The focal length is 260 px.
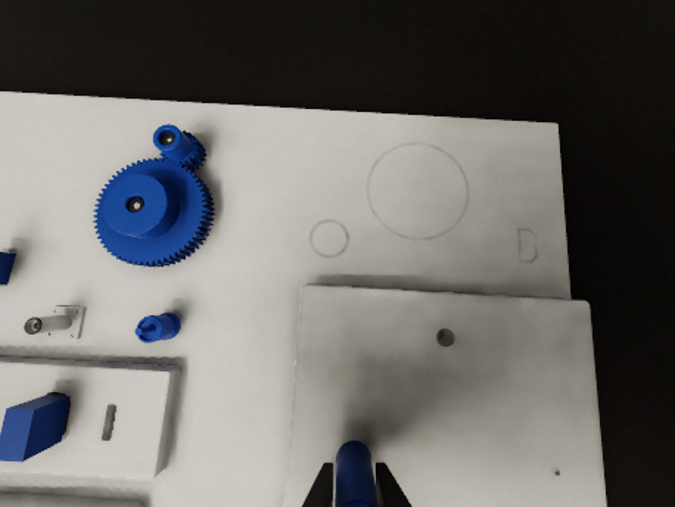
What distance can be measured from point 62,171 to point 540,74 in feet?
1.033

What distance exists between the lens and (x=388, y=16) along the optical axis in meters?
0.184

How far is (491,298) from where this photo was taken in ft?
0.435

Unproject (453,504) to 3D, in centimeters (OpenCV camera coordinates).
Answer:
(5.4, 11.6, 11.9)

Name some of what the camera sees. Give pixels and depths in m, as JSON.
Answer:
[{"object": "blue cylinder", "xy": [352, 506], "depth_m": 0.088}, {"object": "blue disc", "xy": [152, 230], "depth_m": 0.137}]

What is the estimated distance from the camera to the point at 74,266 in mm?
155

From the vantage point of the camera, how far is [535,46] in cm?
17.7

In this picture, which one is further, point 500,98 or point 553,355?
point 500,98

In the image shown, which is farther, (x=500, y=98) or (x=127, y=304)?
(x=500, y=98)

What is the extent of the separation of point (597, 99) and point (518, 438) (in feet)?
0.714

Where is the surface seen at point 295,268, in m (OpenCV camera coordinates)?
(-0.024, 0.009, 0.151)

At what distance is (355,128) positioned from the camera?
16.4 centimetres

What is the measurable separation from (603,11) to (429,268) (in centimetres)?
23.1

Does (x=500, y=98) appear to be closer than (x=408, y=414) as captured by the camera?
No

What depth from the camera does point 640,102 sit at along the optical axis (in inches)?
6.66

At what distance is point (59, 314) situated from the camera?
0.149m

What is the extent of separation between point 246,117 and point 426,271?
14.7cm

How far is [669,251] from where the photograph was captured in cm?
15.4
